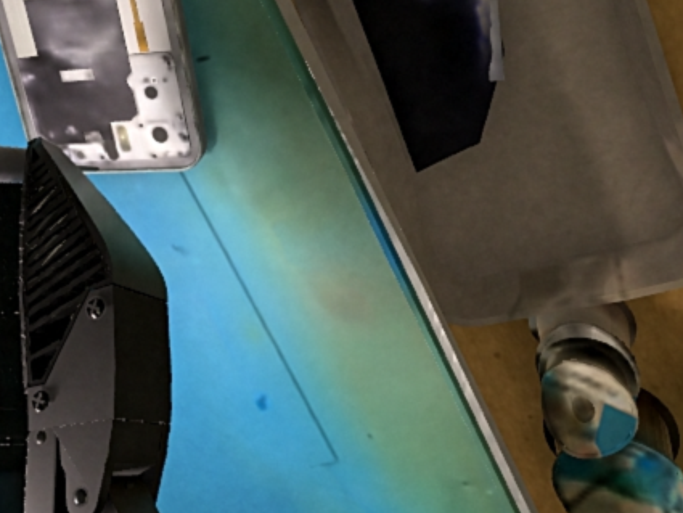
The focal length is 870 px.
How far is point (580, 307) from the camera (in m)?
0.37
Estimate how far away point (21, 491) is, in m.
0.22
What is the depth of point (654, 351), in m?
0.39
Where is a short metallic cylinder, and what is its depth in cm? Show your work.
Location: (576, 389)
Endpoints: (588, 338), (588, 457)
Size in the image = 457 − 338 = 119 px
Real size ≈ 5.0 cm
Distance from the camera = focal length × real size / size in the image = 870 × 5.0 / 119 = 36.6 cm
